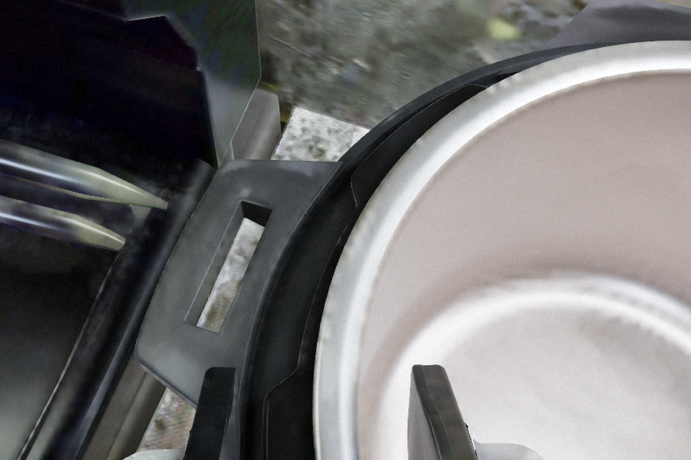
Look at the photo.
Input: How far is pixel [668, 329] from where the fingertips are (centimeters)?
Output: 19
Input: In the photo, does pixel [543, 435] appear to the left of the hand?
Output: Nope
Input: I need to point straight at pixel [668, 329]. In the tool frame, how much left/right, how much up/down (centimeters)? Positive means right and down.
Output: (14, 4)
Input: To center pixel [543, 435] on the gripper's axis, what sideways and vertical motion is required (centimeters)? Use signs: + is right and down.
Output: (8, 7)
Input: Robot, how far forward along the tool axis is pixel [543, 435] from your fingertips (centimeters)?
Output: 10
